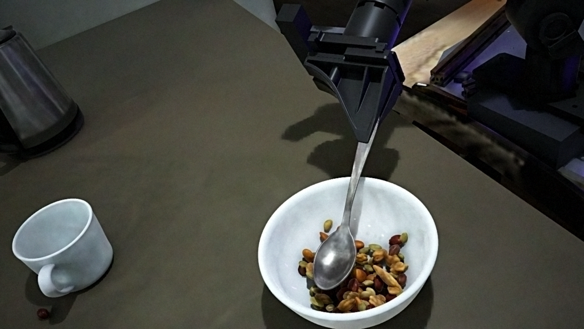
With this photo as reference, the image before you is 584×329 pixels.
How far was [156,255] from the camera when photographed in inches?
23.00

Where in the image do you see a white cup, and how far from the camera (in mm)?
(74, 229), 602 mm

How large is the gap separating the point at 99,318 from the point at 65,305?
2.10 inches

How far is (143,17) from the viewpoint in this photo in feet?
3.847

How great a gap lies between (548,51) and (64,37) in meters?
1.676

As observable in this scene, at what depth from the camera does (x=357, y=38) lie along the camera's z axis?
513 millimetres

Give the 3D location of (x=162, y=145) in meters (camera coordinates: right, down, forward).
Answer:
(-0.198, -0.030, 0.755)

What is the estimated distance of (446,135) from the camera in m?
0.724

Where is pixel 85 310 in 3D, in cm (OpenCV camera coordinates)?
(-22.8, 16.1, 54.5)

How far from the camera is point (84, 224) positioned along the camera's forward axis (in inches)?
23.52

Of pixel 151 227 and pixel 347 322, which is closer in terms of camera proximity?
pixel 347 322

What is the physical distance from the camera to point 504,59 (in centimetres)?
71.2

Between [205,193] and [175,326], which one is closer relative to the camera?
[175,326]

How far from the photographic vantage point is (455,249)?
0.503m

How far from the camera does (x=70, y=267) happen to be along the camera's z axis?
1.746 ft

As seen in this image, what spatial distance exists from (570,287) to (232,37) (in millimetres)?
753

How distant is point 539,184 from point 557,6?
206 millimetres

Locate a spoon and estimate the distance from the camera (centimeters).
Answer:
(335, 264), 46.1 centimeters

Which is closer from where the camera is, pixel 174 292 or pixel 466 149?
pixel 174 292
